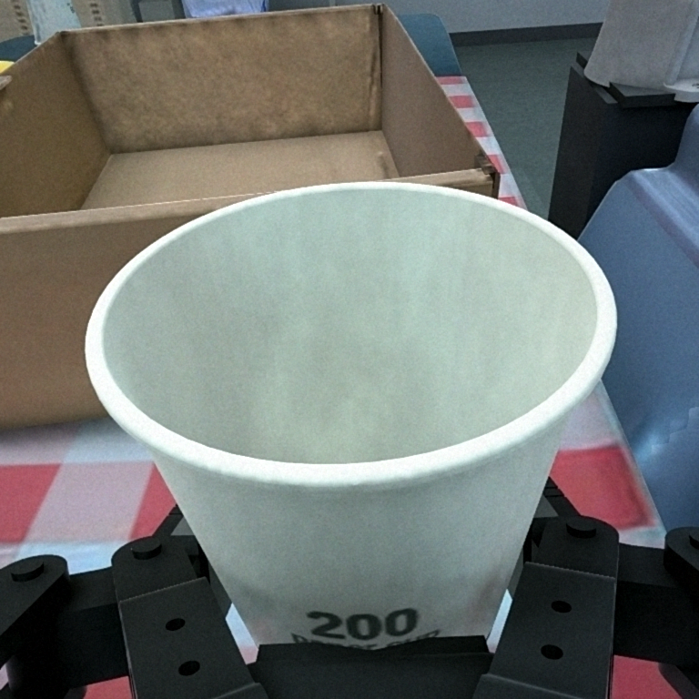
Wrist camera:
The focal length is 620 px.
For this image, determine the depth of pixel <53, 531>. [centimetres] Format: JSON
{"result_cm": 24.1}
Depth of the white paper cup located at <371, 412> from the viewer? [centimetres] Format: JSON
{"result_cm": 14.5}
Is pixel <364, 154> in excess of 83 centimeters from the lens? Format: JSON
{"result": false}
If I'm looking through this camera, how far away is pixel <602, 122>? [centimetres] Format: JSON
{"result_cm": 61.2}
Estimate how far from the lens pixel <639, 30> is. [centimetres] Format: JSON
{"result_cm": 58.3}
Depth of pixel <233, 126> minus depth of pixel <417, 55>? [centimetres] Format: JSON
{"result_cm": 18.0}
